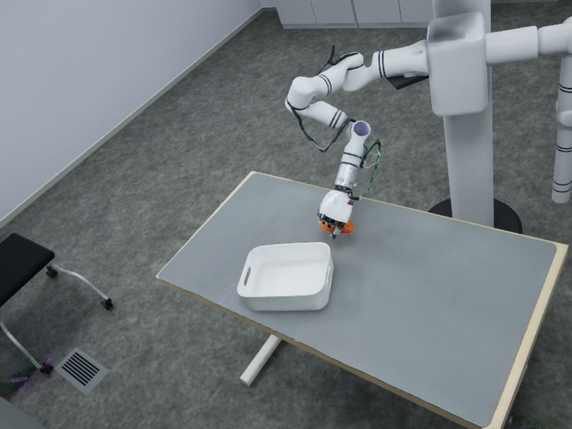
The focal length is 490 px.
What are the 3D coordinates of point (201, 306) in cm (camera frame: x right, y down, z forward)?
(-46.0, 50.0, 265.5)

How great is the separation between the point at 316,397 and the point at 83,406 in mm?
1191

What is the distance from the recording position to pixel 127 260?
312.4cm

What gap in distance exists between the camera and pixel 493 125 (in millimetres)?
3025

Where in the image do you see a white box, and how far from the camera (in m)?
(299, 281), 1.553 m

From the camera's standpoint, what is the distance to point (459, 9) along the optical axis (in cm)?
152.5

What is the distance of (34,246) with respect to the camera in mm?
2675

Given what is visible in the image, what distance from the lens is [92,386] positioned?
2.478 m

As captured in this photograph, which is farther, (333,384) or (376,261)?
(333,384)

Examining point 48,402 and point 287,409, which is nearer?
point 287,409

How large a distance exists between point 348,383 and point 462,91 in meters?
1.276

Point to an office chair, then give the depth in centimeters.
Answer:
(22, 265), 257.7 centimeters

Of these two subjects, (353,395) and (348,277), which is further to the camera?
(353,395)

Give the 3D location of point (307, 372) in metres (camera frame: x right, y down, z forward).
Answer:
(0.095, 0.708, 2.184)

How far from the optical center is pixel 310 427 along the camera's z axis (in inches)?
78.80

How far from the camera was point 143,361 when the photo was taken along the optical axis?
250.0 cm

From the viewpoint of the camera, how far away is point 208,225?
189.7cm

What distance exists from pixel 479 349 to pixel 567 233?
1.396 meters

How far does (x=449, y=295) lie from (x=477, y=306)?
0.264 feet
